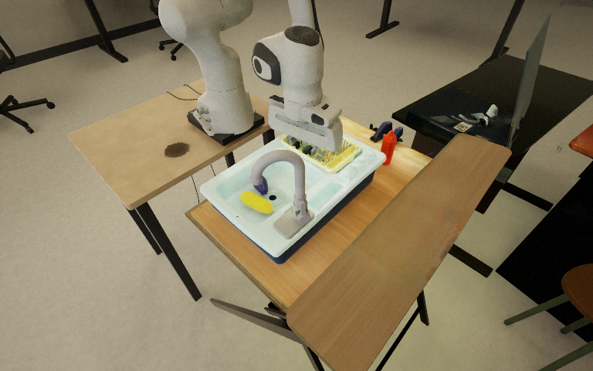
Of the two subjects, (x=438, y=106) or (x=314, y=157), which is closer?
(x=314, y=157)

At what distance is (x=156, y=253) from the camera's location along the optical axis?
4.935 ft

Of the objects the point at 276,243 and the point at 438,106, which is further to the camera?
the point at 438,106

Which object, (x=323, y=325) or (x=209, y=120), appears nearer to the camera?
(x=323, y=325)

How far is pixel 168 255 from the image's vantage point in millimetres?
1066

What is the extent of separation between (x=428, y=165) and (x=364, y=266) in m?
0.320

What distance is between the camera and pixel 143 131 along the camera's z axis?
3.299ft

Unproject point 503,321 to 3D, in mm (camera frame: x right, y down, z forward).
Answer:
(872, 573, 1247)

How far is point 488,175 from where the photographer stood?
0.663 metres

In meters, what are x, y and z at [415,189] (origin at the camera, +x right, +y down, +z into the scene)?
(0.255, 0.009, 0.637)

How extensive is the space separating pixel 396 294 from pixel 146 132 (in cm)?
92.0

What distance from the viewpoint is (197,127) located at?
989 millimetres

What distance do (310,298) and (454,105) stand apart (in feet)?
3.292

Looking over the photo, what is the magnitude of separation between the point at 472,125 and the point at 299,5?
0.752 metres

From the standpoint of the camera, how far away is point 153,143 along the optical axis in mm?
959

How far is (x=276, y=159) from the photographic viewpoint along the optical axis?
46.7 centimetres

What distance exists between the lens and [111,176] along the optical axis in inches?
33.61

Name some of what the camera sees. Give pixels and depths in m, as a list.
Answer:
- blue clamp [388,124]: 0.900 m
- black case [438,123]: 1.055 m
- red squeeze bottle [386,148]: 0.788 m
- stool [571,285]: 0.888 m
- grey faucet spout [282,154]: 0.467 m
- yellow dish rack [351,153]: 0.737 m
